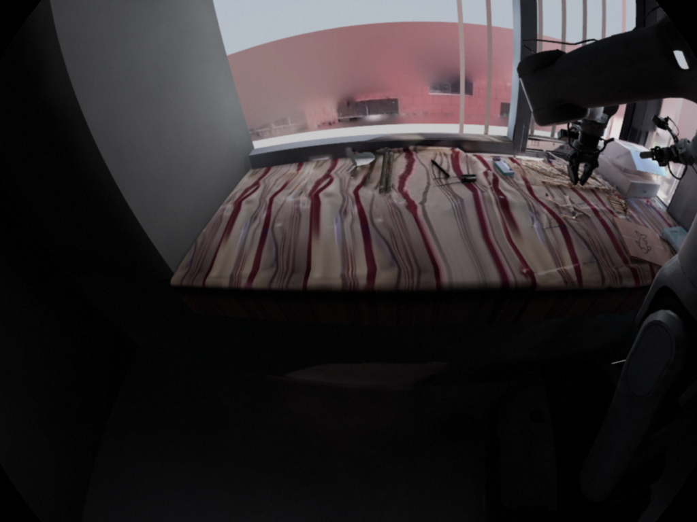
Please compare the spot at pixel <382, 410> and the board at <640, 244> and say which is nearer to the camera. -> board at <640, 244>
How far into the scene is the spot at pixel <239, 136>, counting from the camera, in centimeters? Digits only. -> 102.2
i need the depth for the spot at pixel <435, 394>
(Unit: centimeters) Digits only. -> 103.1
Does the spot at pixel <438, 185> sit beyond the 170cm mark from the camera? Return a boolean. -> false
